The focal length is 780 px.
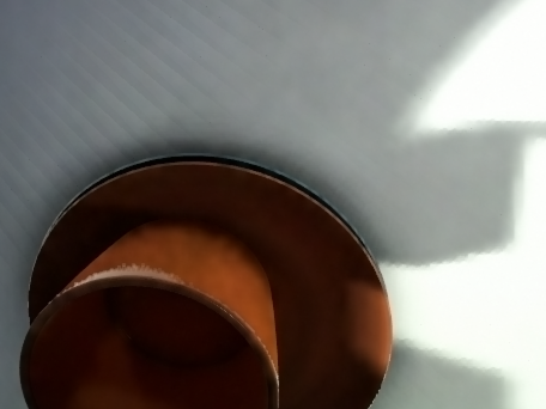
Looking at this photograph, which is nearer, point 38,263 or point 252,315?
point 252,315

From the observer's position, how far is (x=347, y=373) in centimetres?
21.2

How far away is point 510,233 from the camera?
0.201 meters

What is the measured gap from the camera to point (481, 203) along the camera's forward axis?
0.650 feet

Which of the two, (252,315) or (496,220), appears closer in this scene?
(252,315)

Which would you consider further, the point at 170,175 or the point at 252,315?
the point at 170,175

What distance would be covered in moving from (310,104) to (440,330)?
7.4 centimetres

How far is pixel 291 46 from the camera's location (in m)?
0.186

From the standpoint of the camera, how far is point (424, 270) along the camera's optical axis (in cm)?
20.8

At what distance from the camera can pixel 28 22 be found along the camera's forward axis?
0.191 m

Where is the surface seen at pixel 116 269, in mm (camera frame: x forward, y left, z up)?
(164, 33, -14)

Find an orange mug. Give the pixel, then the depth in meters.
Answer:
(158, 293), 0.207 meters

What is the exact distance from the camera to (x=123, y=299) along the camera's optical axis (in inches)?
8.20

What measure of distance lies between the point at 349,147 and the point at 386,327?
4.7 centimetres

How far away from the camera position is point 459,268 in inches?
8.13

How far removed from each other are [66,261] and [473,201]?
107 mm

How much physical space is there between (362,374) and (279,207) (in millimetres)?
53

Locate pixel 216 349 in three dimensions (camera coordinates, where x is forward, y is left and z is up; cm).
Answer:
(21.2, 1.5, -4.0)
